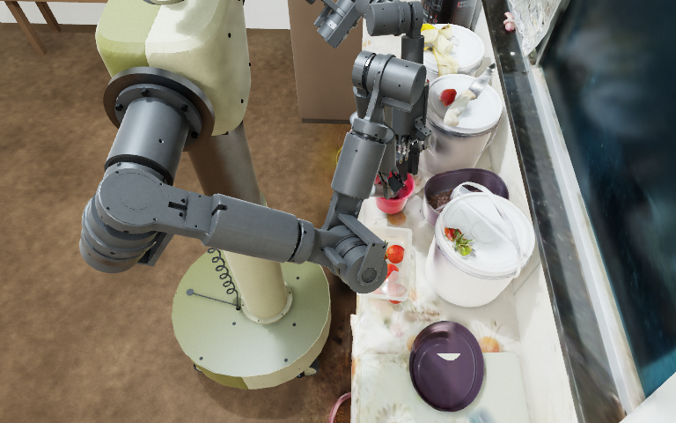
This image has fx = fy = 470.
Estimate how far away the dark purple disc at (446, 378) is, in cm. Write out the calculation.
Real size ≈ 17.6 cm
Edges: (446, 320), (446, 412)
Apparent size = 412 - 320 = 92 px
Distance from the camera = focal length · real size / apparent size = 470 · 17.6 / 92 = 89.9 cm
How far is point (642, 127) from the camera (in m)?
0.72
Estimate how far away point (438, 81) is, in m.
1.14
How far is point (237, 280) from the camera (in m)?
1.49
